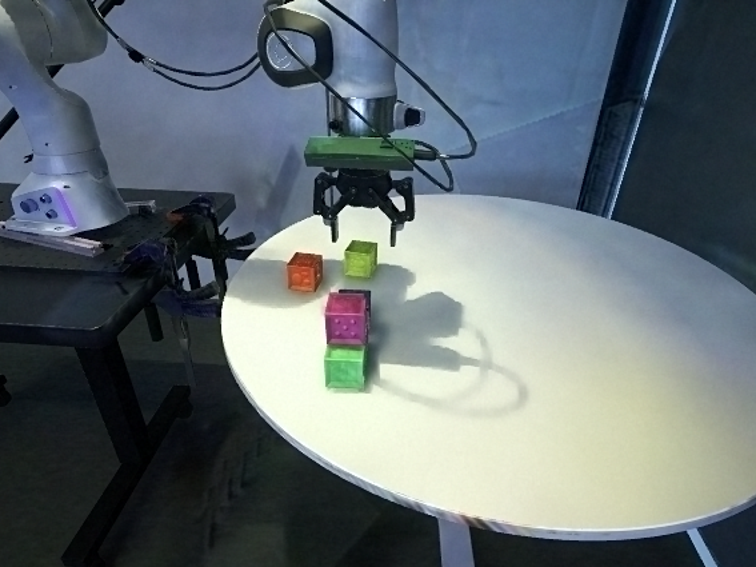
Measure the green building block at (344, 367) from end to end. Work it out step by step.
Real size: about 6.0 cm
Edge pixels: (344, 345), (344, 388)
Size in pixels = 388 - 345 = 43 px
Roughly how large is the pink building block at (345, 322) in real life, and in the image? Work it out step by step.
Real size: about 7.3 cm
Edge pixels: (345, 293), (345, 345)
Size in pixels = 345 - 293 = 52 px
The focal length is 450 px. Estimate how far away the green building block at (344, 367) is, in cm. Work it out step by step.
Depth = focal length * real size / size in pixels = 450 * 6.0 / 43 = 62.8 cm
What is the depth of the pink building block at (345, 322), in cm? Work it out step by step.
Depth = focal length * real size / size in pixels = 450 * 7.3 / 52 = 63.2 cm
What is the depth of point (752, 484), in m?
0.506
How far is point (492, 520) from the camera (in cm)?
47.0
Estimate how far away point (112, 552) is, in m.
1.175
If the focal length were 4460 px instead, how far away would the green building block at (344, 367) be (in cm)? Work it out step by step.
Depth = focal length * real size / size in pixels = 4460 * 6.0 / 43 = 622.3 cm
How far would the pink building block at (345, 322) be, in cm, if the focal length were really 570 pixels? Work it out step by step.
Depth = focal length * real size / size in pixels = 570 * 7.3 / 52 = 80.0 cm
